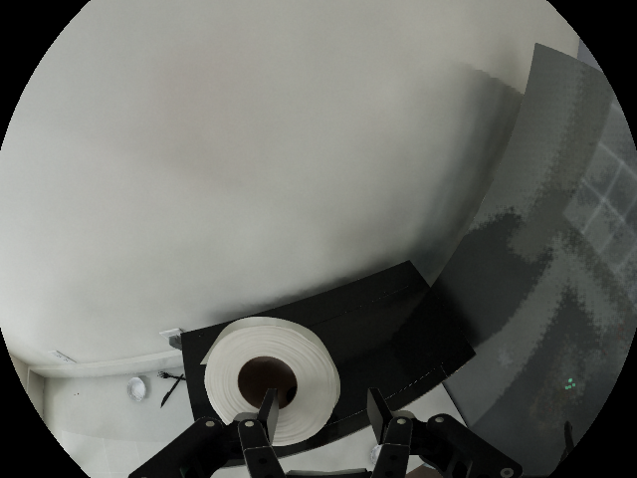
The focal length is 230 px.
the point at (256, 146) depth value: 28.4cm
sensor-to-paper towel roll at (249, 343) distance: 15.6cm
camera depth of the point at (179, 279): 38.6cm
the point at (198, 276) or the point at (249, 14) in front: the point at (249, 14)
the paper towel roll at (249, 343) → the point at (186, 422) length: 70.5cm
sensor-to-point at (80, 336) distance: 35.3cm
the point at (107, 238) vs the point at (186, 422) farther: the point at (186, 422)
